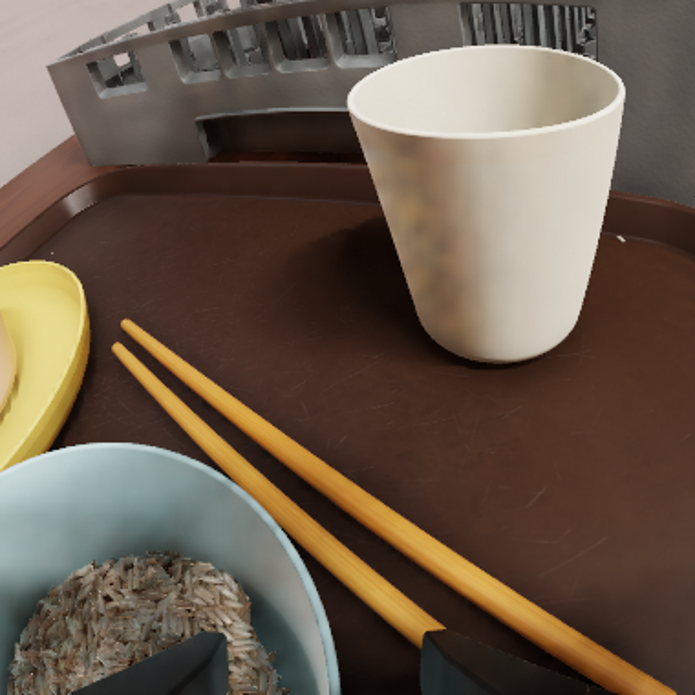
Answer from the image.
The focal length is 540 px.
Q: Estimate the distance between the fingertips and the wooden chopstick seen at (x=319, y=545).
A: approximately 54 mm
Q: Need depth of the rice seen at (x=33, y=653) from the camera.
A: approximately 121 mm
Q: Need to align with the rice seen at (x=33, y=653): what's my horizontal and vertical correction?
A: left: 79 mm, then down: 31 mm
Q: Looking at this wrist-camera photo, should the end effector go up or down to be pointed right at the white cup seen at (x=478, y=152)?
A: up
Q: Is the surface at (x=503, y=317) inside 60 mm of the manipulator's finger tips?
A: nope
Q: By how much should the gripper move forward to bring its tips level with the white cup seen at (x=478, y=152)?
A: approximately 22 mm
